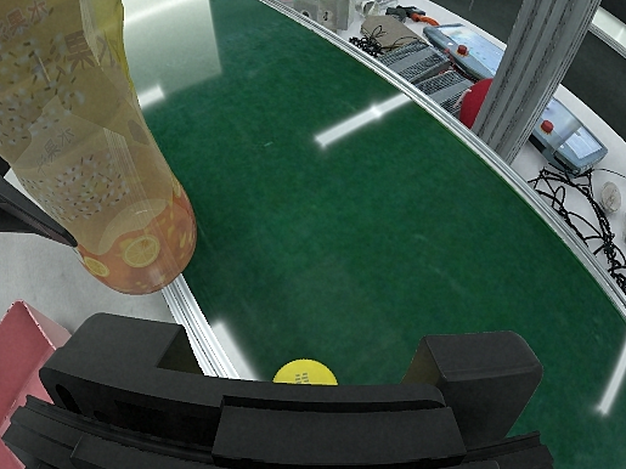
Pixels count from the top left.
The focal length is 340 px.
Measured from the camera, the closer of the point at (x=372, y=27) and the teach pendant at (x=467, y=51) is the teach pendant at (x=467, y=51).
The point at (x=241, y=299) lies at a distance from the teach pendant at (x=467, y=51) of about 814 millimetres.
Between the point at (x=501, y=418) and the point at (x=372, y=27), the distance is 1104 millimetres.
